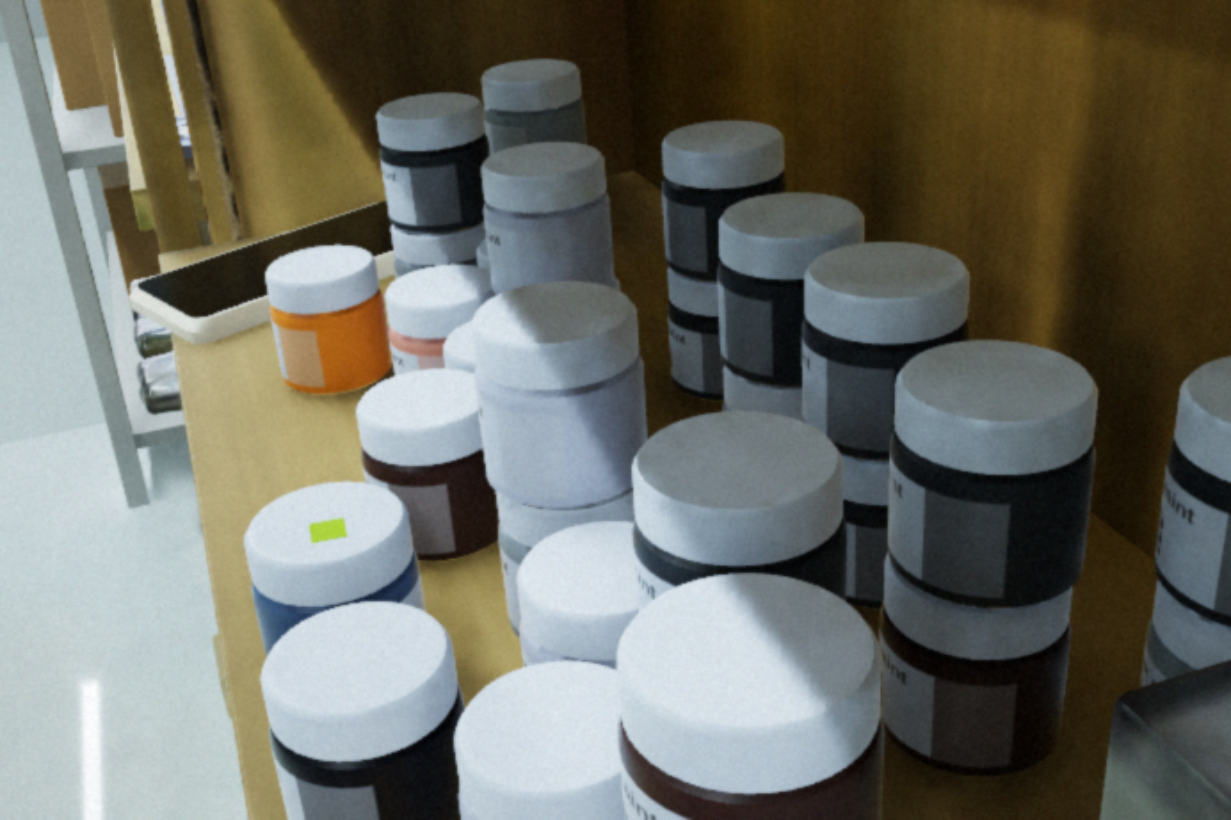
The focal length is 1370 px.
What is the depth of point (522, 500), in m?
0.387
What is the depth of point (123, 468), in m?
1.982
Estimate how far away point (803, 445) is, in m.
0.303
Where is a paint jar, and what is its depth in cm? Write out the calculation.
Pixel: (986, 529)
Endpoints: (888, 515), (1086, 526)
Size in pixels = √((1086 - 888)² + (526 - 515)²) = 198 px
True size ≈ 4.7 cm
Depth = focal length · true size / size in pixels = 1370 · 4.7 / 198 = 32.5 cm
